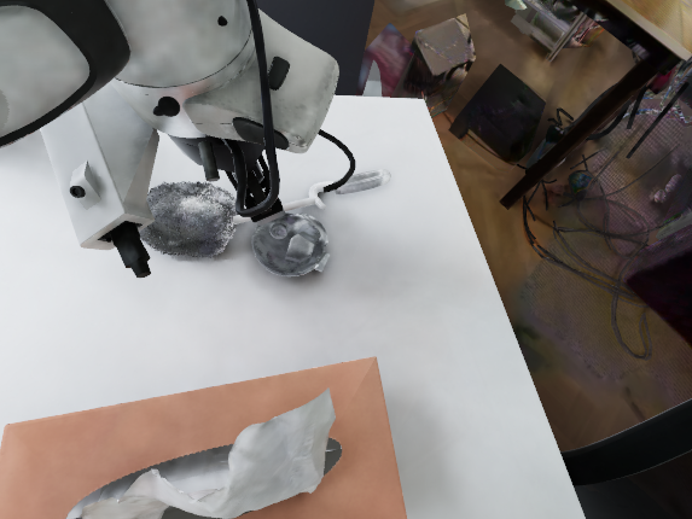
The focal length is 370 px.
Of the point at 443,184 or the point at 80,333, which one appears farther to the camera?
the point at 443,184

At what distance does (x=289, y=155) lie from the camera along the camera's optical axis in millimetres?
519

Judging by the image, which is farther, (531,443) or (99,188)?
(531,443)

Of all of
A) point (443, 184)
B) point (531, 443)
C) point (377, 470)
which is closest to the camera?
point (377, 470)

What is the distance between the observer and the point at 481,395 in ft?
1.407

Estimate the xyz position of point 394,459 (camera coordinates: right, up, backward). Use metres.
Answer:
(0.040, -0.143, -0.276)

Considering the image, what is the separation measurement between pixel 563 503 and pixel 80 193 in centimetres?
52.1

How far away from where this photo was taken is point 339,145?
28.6 cm

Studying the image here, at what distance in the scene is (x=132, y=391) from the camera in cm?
37.7

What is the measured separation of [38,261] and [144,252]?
26.6 centimetres

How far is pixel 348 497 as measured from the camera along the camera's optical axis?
10.26 inches

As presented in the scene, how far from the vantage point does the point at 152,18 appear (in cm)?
15.6

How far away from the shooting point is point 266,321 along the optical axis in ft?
1.386

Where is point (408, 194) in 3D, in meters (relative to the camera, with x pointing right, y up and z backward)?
(0.100, 0.099, -0.529)

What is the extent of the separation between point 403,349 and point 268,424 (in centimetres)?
27.1

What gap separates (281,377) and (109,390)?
0.192 m

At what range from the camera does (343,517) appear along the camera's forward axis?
25.7 cm

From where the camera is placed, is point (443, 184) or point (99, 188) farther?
point (443, 184)

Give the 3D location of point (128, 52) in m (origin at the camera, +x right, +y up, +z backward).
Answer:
(-0.089, 0.089, -0.161)

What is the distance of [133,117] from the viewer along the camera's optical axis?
0.238 meters

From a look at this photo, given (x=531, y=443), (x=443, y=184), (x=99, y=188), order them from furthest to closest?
(x=443, y=184) > (x=531, y=443) > (x=99, y=188)

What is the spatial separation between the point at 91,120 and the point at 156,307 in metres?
0.223

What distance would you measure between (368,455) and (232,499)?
11.5 cm
